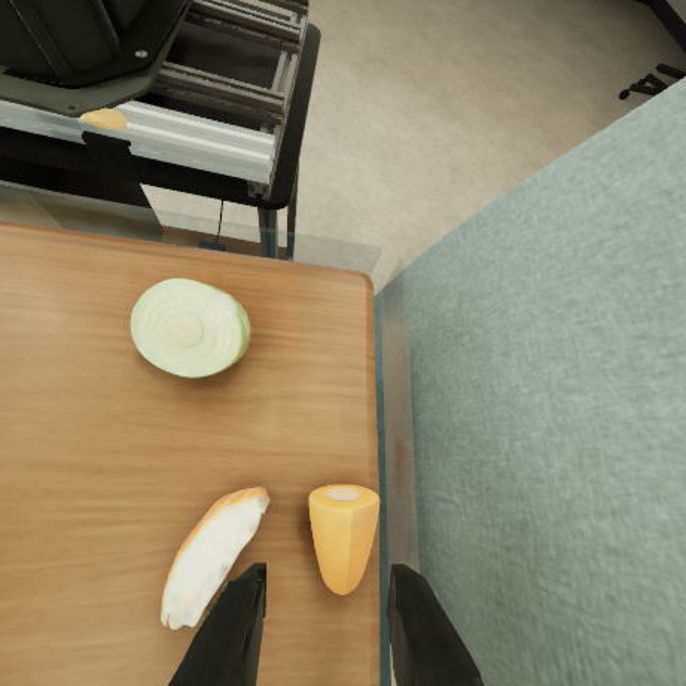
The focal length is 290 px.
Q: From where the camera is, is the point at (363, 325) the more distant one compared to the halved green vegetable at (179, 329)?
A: yes
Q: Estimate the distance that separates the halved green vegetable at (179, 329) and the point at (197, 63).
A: 0.36 m
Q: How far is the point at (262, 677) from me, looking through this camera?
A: 0.14 m
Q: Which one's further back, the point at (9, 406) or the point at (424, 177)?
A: the point at (424, 177)
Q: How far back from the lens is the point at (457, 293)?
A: 0.24 m
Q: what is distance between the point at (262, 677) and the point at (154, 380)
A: 0.15 m
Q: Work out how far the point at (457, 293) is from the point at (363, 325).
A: 0.09 m
